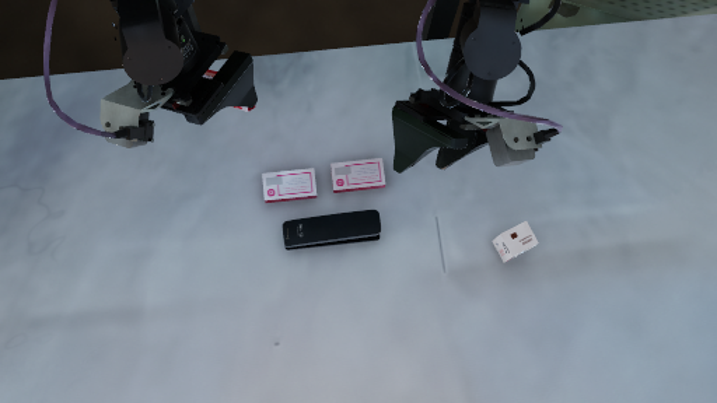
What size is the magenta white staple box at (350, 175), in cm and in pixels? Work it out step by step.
Physical size ≈ 6.6 cm
Edge pixels: (332, 178), (383, 172)
Apparent size = √((383 − 332)² + (178 − 172)²) = 51 px
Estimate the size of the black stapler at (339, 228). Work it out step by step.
Physical size ≈ 12.2 cm
Edge pixels: (283, 235), (380, 224)
Apparent size = √((380 − 283)² + (235 − 224)²) = 98 px
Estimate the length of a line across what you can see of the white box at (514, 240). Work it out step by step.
Physical size ≈ 3.2 cm
Edge pixels: (508, 229), (521, 253)
Apparent size = √((521 − 508)² + (253 − 229)²) = 27 px
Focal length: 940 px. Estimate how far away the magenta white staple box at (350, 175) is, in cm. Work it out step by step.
Depth = focal length × physical size / apparent size = 940 × 6.6 / 51 = 121.6 cm
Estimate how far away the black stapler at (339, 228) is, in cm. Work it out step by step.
Depth = focal length × physical size / apparent size = 940 × 12.2 / 98 = 117.0 cm
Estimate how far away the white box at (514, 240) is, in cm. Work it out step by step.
Depth = focal length × physical size / apparent size = 940 × 3.2 / 27 = 111.4 cm
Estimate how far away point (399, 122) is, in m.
1.042
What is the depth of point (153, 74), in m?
0.900
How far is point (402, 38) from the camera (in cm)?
188.9
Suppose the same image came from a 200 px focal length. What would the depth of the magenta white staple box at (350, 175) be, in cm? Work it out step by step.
Depth = focal length × physical size / apparent size = 200 × 6.6 / 51 = 25.9 cm
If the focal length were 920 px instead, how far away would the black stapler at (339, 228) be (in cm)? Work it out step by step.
Depth = focal length × physical size / apparent size = 920 × 12.2 / 98 = 114.5 cm
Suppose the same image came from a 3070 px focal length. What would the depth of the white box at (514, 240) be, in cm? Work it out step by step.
Depth = focal length × physical size / apparent size = 3070 × 3.2 / 27 = 363.9 cm
